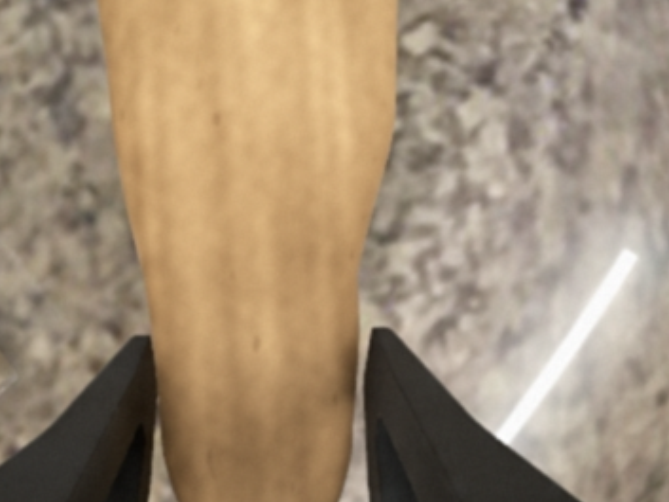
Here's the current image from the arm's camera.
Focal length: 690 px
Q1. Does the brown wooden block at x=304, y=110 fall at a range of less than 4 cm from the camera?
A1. no

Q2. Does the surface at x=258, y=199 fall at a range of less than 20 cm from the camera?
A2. yes

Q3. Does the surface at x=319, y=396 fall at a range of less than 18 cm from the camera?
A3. yes

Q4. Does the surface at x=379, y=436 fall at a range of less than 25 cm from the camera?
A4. yes

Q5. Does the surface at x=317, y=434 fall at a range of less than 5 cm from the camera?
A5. no

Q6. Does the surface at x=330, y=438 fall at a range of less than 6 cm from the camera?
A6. no

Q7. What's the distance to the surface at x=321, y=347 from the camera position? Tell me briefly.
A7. The camera is separated from the surface at x=321, y=347 by 10.1 cm.

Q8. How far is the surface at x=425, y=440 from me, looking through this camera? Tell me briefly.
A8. The depth of the surface at x=425, y=440 is 7.7 cm.

